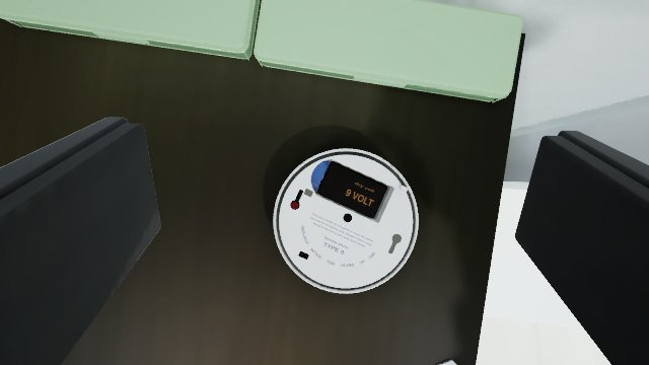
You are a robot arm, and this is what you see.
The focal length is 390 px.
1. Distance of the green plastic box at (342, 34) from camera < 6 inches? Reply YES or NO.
NO
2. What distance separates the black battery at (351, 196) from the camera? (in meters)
It's about 0.275 meters away.
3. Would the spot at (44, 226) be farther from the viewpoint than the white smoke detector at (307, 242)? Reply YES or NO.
NO
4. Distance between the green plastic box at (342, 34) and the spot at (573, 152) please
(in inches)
roughly 9.3 inches
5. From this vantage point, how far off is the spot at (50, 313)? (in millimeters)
Roughly 48 millimeters.
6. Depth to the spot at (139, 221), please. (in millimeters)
Around 71 millimeters.
